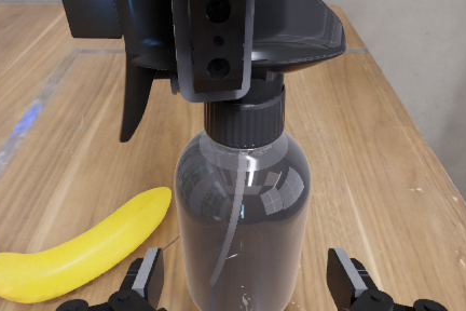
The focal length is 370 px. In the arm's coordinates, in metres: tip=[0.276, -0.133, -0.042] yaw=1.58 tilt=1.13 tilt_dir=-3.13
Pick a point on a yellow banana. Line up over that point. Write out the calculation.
Yellow banana: at (15, 273)
Spot straight below the gripper: (243, 291)
Offset right in the image ≈ -0.159 m
Offset up in the image ≈ 0.029 m
Image right, in the arm's axes = (cos(yaw), sin(yaw)) = (cos(1.58), sin(1.58)) = (-0.009, 1.000)
Image up, in the arm's axes = (-sin(yaw), cos(yaw)) = (-1.000, -0.009)
Move = offset right × image right + offset up × image up = -0.159 × (-0.009, 1.000) + 0.029 × (-1.000, -0.009) = (-0.028, -0.159) m
Goal = tip + move = (0.276, -0.133) + (-0.028, -0.159) = (0.248, -0.292) m
Distance to move = √((-0.028)² + (-0.159)²) = 0.161 m
Lined up before moving (within 0.02 m)? 0.161 ≥ 0.02, so no
